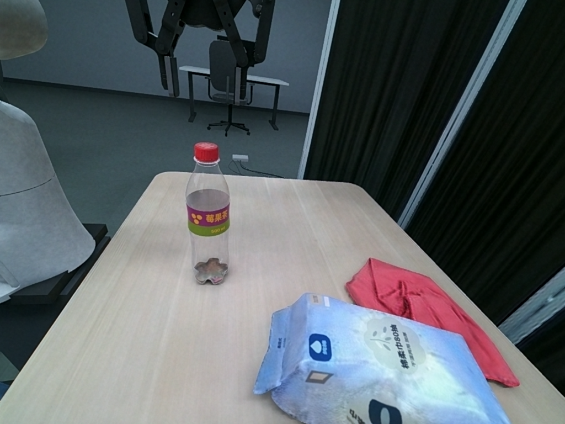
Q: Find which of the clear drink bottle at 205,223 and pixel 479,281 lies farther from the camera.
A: Pixel 479,281 is further.
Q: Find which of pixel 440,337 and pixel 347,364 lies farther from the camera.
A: Pixel 440,337 is further.
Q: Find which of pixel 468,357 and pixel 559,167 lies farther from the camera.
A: Pixel 559,167 is further.
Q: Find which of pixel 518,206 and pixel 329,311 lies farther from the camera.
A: Pixel 518,206 is further.
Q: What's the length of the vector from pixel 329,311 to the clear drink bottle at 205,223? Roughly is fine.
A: About 20 centimetres, straight-line.
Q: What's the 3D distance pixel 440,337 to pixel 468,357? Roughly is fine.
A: Straight line: 3 centimetres.
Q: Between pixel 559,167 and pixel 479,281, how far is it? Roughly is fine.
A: Somewhere around 38 centimetres.
